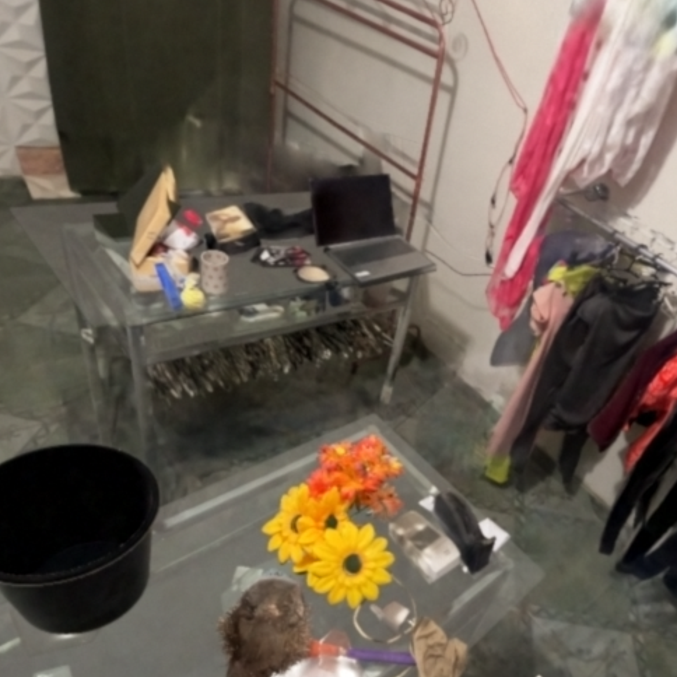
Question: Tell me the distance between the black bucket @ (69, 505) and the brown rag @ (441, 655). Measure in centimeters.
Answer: 67.9

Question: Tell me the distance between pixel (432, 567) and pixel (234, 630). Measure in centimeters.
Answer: 37.9

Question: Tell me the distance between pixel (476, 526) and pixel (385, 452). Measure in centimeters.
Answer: 32.2

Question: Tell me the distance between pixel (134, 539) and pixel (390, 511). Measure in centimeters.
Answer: 38.6

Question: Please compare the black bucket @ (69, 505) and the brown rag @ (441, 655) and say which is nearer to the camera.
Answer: brown rag

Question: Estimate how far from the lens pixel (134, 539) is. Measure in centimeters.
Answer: 86.4

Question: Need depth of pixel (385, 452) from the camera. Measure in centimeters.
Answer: 97.0

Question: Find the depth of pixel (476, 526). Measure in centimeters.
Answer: 110.8

